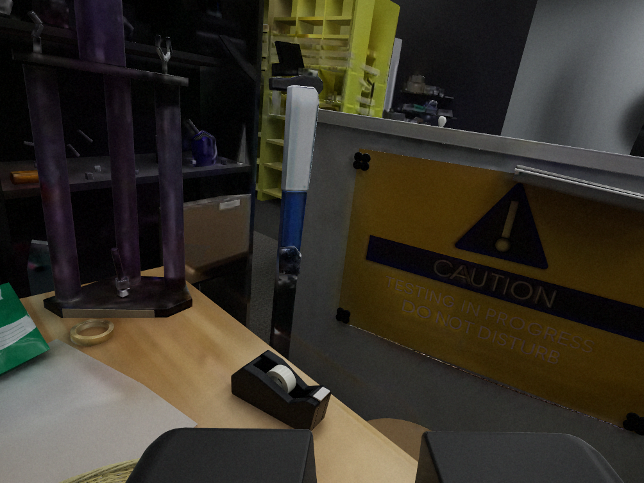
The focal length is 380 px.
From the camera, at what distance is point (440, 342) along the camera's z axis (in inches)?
47.29

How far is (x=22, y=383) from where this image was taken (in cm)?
55.3

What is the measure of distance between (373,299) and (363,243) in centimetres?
19.6

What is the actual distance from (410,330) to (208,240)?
90.5 cm

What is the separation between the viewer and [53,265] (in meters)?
0.69

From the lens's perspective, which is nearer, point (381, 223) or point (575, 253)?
point (575, 253)

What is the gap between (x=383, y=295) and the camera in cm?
126.0

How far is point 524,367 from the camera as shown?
1.09 metres

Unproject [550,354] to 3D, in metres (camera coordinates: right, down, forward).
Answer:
(0.629, 0.310, 1.049)

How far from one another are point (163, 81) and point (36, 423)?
20.84 inches

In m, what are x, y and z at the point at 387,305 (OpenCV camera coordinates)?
(0.217, 0.211, 1.262)

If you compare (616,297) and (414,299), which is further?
(414,299)

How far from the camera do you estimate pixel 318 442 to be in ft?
1.70

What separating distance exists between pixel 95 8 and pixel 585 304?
1204 mm

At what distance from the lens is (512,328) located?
1082mm

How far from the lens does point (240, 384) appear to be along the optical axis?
22.20 inches
